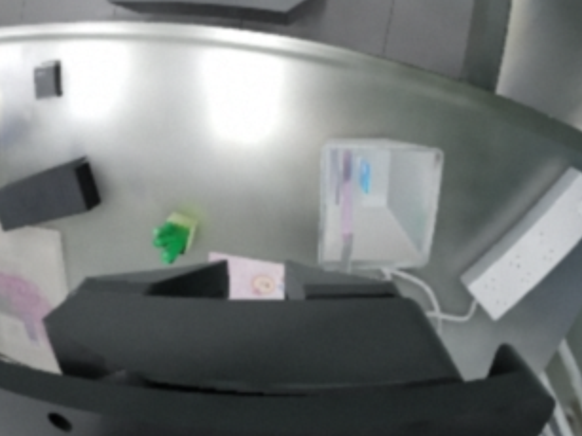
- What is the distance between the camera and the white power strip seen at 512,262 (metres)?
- Somewhere near 0.36 m.
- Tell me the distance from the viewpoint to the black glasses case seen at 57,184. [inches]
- Looks like 13 in.
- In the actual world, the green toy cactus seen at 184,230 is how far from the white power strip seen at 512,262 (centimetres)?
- Close to 37 cm.
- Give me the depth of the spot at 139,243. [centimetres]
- Roughly 39 cm from the viewpoint.
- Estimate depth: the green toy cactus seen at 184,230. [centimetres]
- Approximately 35 cm.
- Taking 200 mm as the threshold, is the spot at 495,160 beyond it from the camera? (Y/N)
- Y
